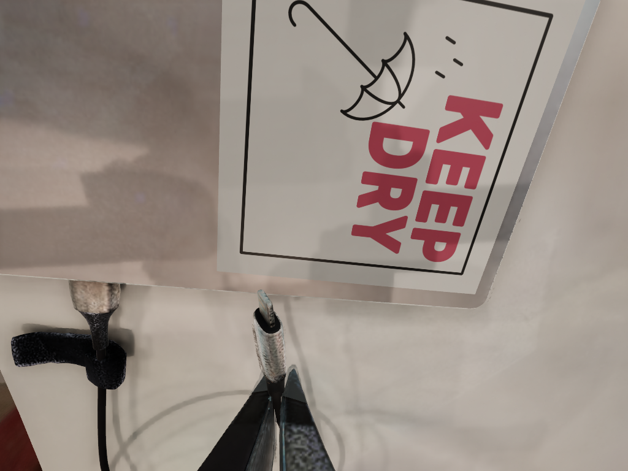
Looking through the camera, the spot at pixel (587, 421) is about 0.16 metres away.
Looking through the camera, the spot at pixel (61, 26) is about 0.07 metres away.
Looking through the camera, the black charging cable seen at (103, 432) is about 0.13 metres away.
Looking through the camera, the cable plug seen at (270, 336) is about 0.07 metres away.
